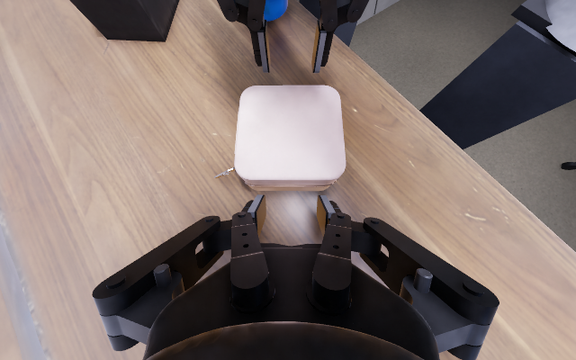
How much farther into the scene does the spot at (508, 157) lie than the pink square box at (292, 138)?
=> 38.4 in
what depth is the spot at (78, 191) at
=> 7.8 in
How far is the spot at (90, 228) from me, looking through this camera?
=> 7.4 in
So how far away from us is the spot at (283, 205) in this picture?
=> 7.6 in
what is distance of the spot at (211, 92) to the camera
=> 9.1 in
